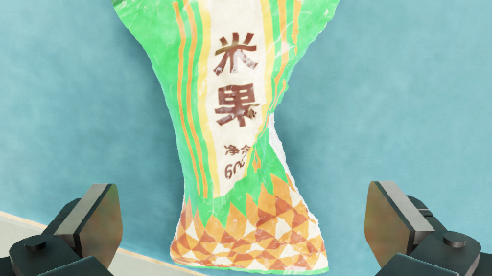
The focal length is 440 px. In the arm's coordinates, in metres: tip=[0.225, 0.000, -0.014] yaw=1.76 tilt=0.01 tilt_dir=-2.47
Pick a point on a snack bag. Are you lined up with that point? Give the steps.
Snack bag: at (228, 65)
Going straight down, the gripper lands at: (242, 158)
Offset right in the picture ≈ -0.006 m
Offset up in the picture ≈ 0.041 m
Picture right, in the arm's axes = (cos(yaw), sin(yaw)) = (cos(1.76), sin(1.76)) = (-0.188, 0.982)
Picture up, in the arm's axes = (-sin(yaw), cos(yaw)) = (-0.982, -0.188)
Move = offset right × picture right + offset up × picture up = -0.006 × (-0.188, 0.982) + 0.041 × (-0.982, -0.188) = (-0.039, -0.014) m
New position = tip + move = (0.225, 0.000) + (-0.039, -0.014) = (0.186, -0.014) m
Distance to move = √((-0.039)² + (-0.014)²) = 0.041 m
Lined up (within 0.02 m)? 0.041 ≥ 0.02, so no
